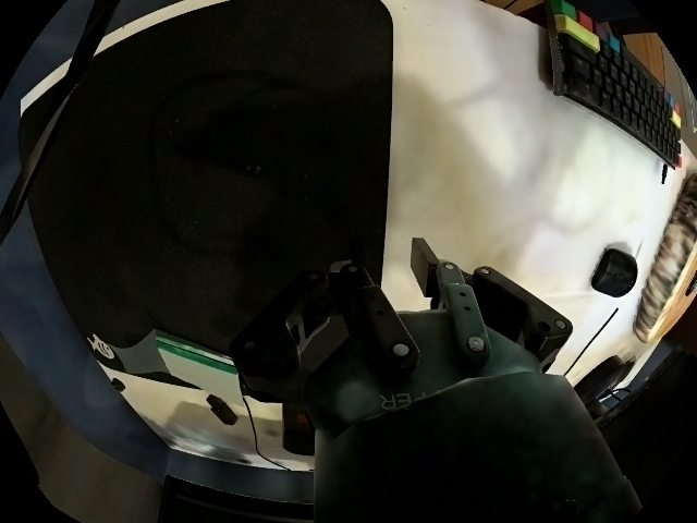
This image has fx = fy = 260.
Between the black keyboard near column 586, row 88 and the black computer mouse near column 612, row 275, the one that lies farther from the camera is the black computer mouse.
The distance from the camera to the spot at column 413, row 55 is 5.5 in.
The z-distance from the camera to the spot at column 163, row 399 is 12.4 in.
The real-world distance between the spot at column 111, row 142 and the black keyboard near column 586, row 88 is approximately 15.4 in.
